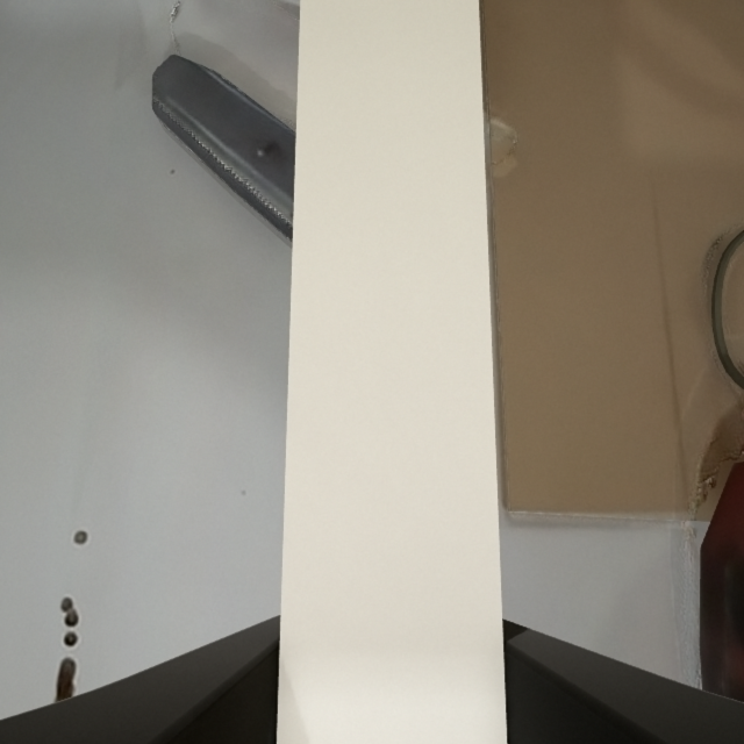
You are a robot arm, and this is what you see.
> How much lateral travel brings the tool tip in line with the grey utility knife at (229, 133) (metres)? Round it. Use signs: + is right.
-0.06
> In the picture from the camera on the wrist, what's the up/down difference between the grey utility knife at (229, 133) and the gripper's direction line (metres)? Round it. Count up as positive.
0.10
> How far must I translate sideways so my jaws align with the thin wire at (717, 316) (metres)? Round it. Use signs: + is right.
0.13
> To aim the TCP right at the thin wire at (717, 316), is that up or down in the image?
up
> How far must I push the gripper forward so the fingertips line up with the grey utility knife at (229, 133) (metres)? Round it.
0.19
